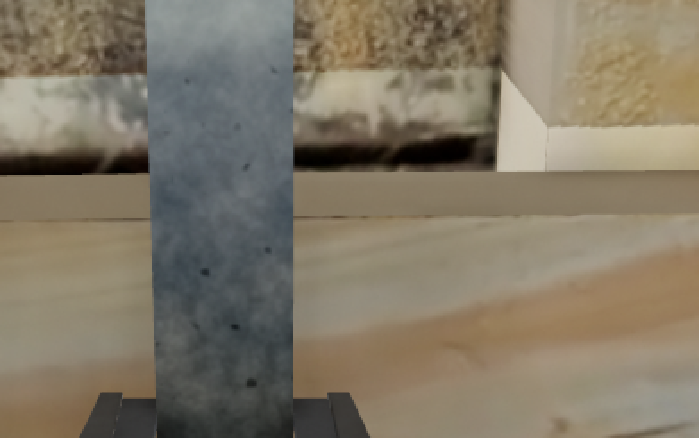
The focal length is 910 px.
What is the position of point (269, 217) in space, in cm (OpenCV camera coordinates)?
(-1.6, 0.0, 17.5)

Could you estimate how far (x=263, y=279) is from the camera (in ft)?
0.582

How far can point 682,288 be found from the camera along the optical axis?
9.75 inches

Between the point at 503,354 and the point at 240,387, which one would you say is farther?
the point at 503,354

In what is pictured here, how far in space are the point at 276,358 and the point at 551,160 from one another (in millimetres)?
135

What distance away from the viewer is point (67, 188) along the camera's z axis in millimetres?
249

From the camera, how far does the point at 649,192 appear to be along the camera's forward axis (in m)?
0.261

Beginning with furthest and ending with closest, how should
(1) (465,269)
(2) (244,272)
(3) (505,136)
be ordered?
(3) (505,136), (1) (465,269), (2) (244,272)

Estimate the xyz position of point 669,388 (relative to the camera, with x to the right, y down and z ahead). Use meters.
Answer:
(0.083, 0.044, 0.256)

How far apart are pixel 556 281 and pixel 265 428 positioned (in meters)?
0.094

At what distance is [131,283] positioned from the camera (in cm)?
22.8

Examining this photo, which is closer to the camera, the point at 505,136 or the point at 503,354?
the point at 503,354

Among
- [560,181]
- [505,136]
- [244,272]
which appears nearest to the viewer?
[244,272]

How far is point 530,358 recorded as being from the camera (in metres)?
0.248

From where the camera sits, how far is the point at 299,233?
230 mm

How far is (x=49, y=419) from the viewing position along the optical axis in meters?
0.236

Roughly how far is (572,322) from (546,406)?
0.024 metres

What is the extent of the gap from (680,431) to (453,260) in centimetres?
7.9

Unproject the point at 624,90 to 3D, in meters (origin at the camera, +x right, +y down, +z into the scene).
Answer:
(0.081, -0.039, 0.282)

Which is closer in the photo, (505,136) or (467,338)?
(467,338)

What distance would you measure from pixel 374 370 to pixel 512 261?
1.78 inches

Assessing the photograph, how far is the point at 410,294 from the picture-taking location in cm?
23.8

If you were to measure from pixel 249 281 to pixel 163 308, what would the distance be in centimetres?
1.8
